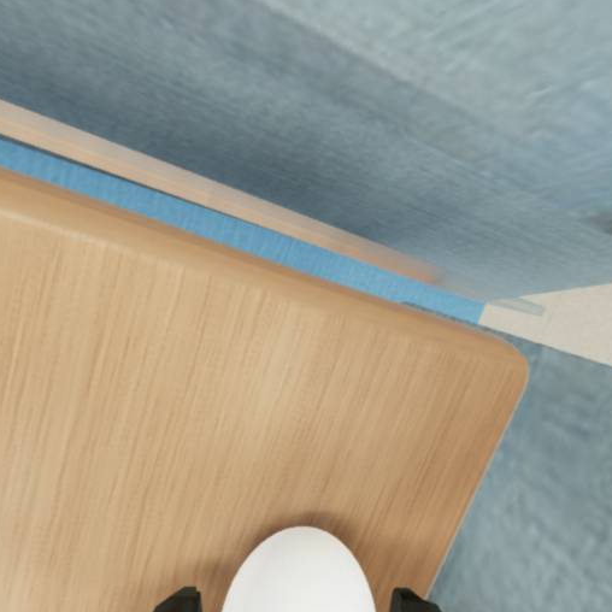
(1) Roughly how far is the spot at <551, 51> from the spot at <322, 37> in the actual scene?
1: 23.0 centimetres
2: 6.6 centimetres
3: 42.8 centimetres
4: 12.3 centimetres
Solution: 2
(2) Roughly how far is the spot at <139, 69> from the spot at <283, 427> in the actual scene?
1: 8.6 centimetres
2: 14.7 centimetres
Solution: 2
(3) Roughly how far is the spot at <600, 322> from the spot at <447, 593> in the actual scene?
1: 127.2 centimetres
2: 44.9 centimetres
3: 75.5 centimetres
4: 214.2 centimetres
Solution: 1
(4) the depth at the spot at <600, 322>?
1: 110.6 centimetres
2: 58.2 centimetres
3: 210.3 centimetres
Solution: 1
